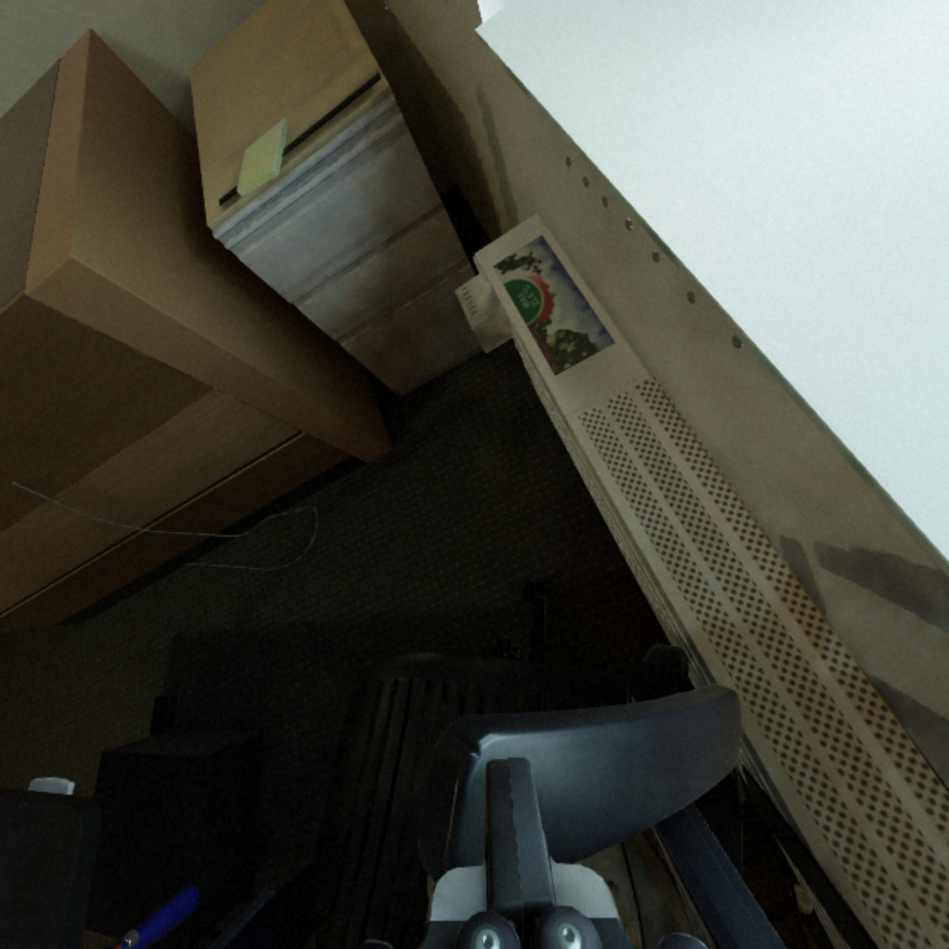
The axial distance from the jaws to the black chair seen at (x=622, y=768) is 4.4 cm.
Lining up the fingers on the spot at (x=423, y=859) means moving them 2.6 cm left and 3.1 cm down.
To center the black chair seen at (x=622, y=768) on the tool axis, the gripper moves 5.2 cm right and 3.2 cm down.
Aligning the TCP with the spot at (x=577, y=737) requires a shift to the right.
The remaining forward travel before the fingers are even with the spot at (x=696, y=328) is 19.3 cm.
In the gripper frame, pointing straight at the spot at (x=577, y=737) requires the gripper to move down.
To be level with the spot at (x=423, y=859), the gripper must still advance 0.9 cm.
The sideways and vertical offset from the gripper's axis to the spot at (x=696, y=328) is 16.3 cm right and 19.7 cm up.
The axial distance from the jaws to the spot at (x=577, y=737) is 3.4 cm.
